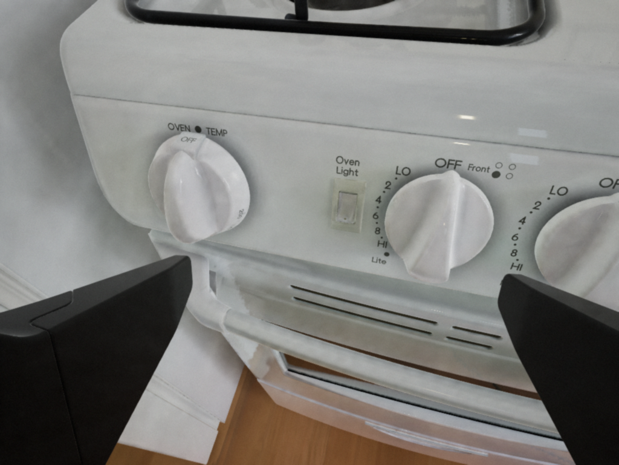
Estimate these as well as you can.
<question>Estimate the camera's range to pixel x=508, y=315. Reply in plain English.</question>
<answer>Around 104 millimetres.</answer>
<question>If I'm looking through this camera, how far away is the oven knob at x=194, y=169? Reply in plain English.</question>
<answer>Close to 197 millimetres.</answer>
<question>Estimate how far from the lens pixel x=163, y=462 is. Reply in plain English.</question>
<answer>It's roughly 911 millimetres from the lens.</answer>
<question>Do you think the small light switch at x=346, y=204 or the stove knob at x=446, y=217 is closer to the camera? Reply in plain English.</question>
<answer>The stove knob is the nearer one.</answer>
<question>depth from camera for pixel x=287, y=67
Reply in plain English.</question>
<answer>It's about 183 millimetres away.</answer>
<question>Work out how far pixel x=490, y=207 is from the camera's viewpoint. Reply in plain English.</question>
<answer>176 millimetres.</answer>
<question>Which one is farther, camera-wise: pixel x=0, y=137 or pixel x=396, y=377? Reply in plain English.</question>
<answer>Pixel x=0, y=137, it's more distant.</answer>
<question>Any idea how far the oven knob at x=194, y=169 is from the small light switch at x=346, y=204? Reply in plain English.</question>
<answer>Close to 81 millimetres.</answer>
